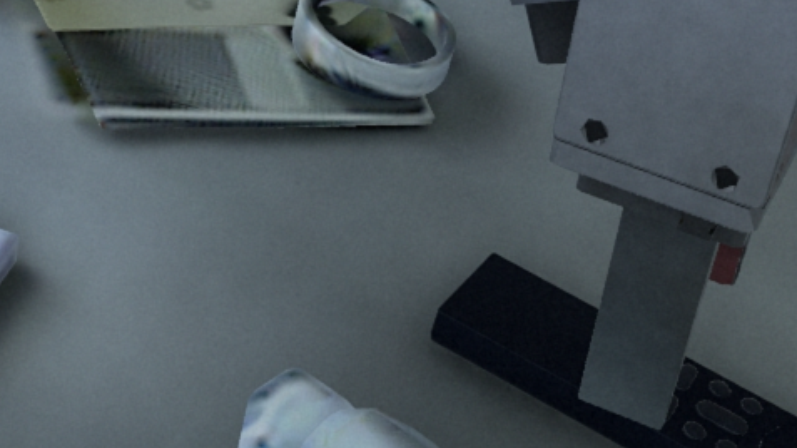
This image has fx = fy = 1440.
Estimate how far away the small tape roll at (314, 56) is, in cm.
52.2
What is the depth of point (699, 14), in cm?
25.5
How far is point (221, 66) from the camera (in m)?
0.515
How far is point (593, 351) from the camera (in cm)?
35.3
